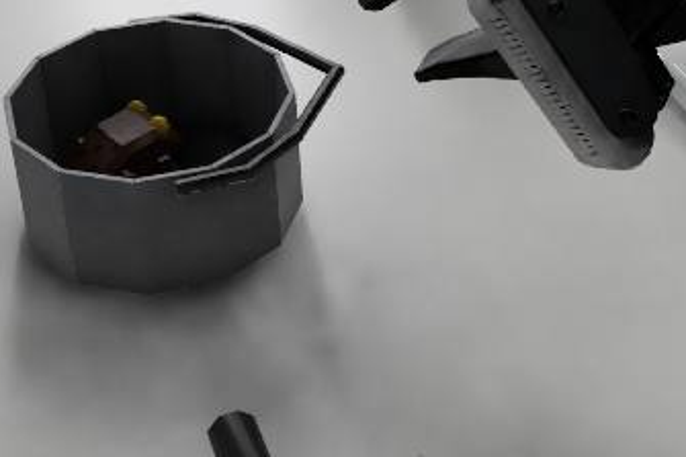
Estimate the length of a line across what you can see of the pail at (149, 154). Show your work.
Real size ≈ 12.4 cm
Endpoints: (17, 180), (312, 124)
Size in pixels = √((312 - 17)² + (180 - 124)²) = 300 px
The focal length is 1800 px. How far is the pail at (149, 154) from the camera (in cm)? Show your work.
Distance from the camera = focal length × real size / size in pixels = 1800 × 12.4 / 300 = 74.4 cm
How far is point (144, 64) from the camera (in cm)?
82.4
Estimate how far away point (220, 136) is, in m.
0.839
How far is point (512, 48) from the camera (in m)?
0.616
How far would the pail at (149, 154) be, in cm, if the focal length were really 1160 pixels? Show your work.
Distance from the camera = focal length × real size / size in pixels = 1160 × 12.4 / 300 = 47.9 cm
